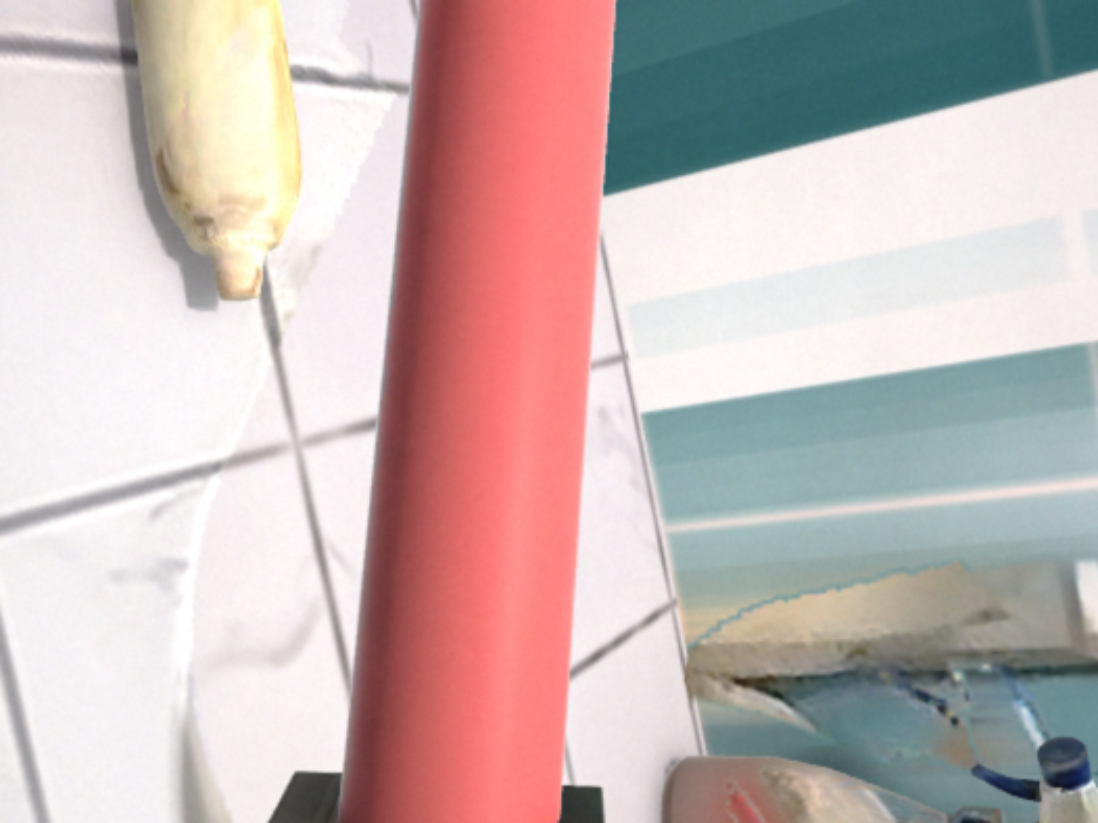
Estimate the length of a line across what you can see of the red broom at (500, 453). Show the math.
Physical span ≈ 2.4 cm
Edge pixels: (375, 441), (584, 462)
Span in pixels = √((584 − 375)² + (462 − 441)²) = 210 px
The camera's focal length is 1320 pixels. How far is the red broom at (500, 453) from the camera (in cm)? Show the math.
Depth = focal length × physical span ÷ span in pixels = 1320 × 2.4 ÷ 210 = 15.1 cm
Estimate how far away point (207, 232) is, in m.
0.452
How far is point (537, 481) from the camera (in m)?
0.144
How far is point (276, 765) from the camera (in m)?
0.484
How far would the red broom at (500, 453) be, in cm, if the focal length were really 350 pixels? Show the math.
Depth = focal length × physical span ÷ span in pixels = 350 × 2.4 ÷ 210 = 4.0 cm
